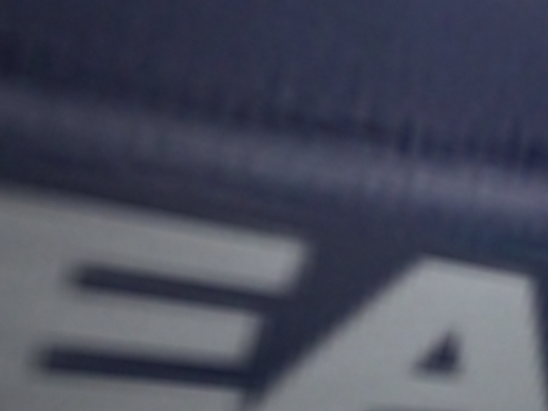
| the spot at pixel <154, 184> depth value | 0.04 m |
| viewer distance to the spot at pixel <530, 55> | 0.05 m |
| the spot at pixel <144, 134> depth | 0.04 m |
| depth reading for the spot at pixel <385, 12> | 0.04 m |
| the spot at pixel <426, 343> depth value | 0.05 m |
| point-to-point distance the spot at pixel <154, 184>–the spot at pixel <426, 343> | 0.02 m |
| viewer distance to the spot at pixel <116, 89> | 0.04 m |
